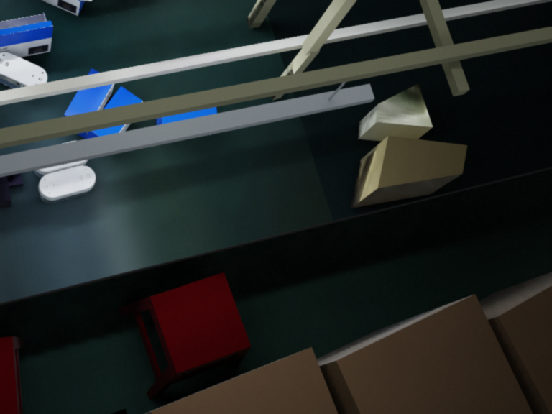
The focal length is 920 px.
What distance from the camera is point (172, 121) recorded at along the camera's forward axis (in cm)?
302.3

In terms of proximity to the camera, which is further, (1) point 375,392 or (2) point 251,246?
(2) point 251,246

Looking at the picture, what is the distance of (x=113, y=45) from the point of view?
10.354 feet

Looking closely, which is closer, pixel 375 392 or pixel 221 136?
pixel 375 392

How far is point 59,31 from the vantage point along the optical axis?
10.220ft

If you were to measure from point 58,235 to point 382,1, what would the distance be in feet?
4.962

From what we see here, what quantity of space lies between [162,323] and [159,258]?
0.349 m

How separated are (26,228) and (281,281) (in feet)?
4.255

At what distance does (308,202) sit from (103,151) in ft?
4.183

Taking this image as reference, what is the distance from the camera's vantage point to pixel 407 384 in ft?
9.800

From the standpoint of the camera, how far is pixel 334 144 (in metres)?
3.290

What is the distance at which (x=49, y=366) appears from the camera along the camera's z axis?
3543 millimetres

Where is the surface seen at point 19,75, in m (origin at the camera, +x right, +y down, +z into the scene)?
(-0.820, -0.419, 2.942)

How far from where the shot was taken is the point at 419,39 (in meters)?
3.507

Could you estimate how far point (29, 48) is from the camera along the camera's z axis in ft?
9.871

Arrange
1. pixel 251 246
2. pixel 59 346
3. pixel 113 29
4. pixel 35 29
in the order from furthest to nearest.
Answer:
pixel 251 246
pixel 59 346
pixel 113 29
pixel 35 29

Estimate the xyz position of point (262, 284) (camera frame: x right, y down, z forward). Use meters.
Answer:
(-0.056, 0.324, 3.867)

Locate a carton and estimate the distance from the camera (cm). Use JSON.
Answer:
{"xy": [386, 172], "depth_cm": 302.9}
